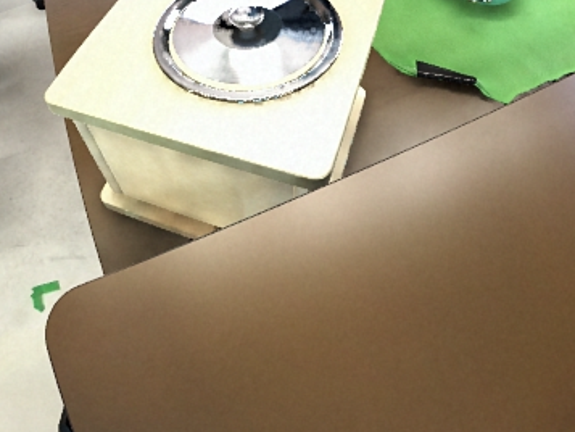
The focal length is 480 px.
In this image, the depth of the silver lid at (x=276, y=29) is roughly 229 mm.
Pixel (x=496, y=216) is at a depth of 169 mm.
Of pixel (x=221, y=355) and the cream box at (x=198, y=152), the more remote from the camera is the cream box at (x=198, y=152).
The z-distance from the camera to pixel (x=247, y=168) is 203 mm.
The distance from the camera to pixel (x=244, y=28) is 226 mm.
